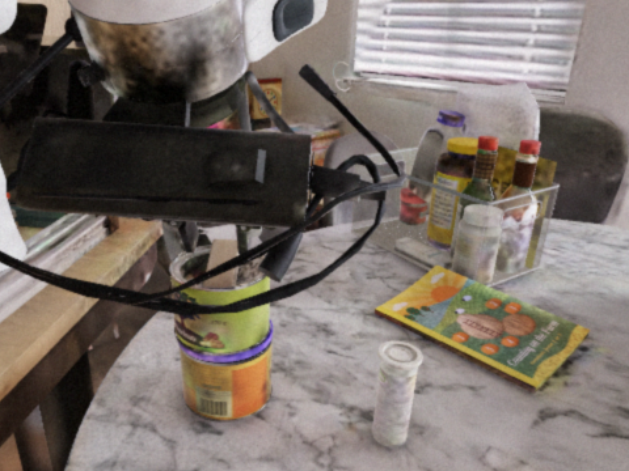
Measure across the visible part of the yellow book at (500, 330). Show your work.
Actual size ~ 18.8 cm
Edge pixels: (411, 286), (563, 362)
Size in the image = sqrt((563 - 411)**2 + (362 - 286)**2) = 170 px
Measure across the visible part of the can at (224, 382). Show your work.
Actual size ~ 8.0 cm
Edge pixels: (182, 387), (270, 378)
Size in the image = sqrt((270 - 182)**2 + (387 - 378)**2) = 88 px
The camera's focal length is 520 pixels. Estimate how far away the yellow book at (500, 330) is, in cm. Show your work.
Depth = focal length * actual size / size in the image = 520 * 18.8 / 170 = 57.5 cm
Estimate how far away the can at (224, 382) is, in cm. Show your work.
Depth = focal length * actual size / size in the image = 520 * 8.0 / 88 = 47.3 cm
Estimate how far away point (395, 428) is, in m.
0.424
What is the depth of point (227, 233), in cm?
156.3
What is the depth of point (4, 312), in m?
0.665
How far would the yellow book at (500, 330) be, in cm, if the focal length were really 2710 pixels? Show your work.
Depth = focal length * actual size / size in the image = 2710 * 18.8 / 170 = 299.7 cm
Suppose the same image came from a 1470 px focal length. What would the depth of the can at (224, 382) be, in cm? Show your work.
Depth = focal length * actual size / size in the image = 1470 * 8.0 / 88 = 133.6 cm
